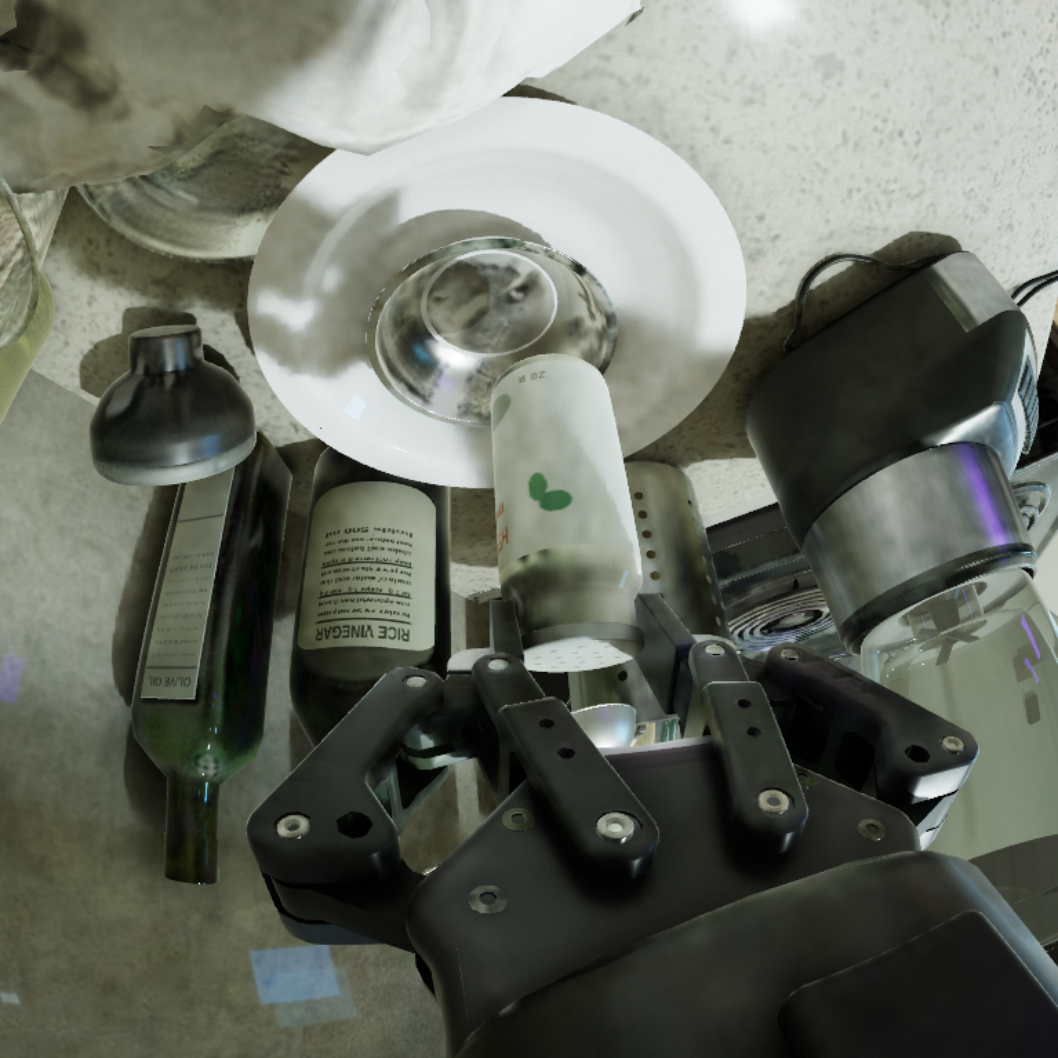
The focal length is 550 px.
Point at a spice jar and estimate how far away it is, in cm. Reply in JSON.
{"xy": [545, 469], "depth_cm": 16.7}
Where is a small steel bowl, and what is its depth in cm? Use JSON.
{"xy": [400, 326], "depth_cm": 25.6}
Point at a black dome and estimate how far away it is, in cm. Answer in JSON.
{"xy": [140, 413], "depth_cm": 21.7}
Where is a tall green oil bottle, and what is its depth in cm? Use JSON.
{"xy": [217, 639], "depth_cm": 26.0}
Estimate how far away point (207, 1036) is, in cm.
19.7
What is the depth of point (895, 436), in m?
0.220
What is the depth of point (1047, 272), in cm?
20.3
